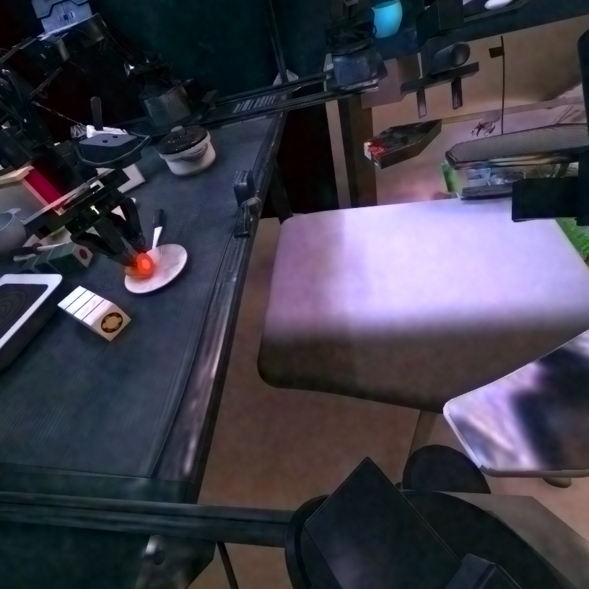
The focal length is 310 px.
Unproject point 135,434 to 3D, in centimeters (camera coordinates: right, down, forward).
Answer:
(-15.7, 13.3, 31.7)

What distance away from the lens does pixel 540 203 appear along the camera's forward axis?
0.209m

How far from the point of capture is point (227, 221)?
516 mm

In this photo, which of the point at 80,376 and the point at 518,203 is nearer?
the point at 518,203

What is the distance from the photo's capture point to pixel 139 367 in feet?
1.205

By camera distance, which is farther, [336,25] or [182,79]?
[182,79]

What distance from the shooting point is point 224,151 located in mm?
707

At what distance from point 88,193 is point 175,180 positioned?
1.086 ft

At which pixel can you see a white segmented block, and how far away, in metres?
(112, 316), 0.396 metres

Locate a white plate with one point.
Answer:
(164,258)

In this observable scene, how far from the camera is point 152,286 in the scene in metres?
0.442

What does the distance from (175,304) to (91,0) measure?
53.2 cm

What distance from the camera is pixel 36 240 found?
0.625 m

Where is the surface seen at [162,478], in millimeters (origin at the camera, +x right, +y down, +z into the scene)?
(-117, 157, 286)

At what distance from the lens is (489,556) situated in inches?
5.58

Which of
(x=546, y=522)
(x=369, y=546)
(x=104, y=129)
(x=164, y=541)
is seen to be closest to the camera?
(x=369, y=546)

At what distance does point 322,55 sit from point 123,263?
33.76 inches

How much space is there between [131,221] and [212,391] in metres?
0.272

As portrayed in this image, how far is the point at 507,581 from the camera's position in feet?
0.218
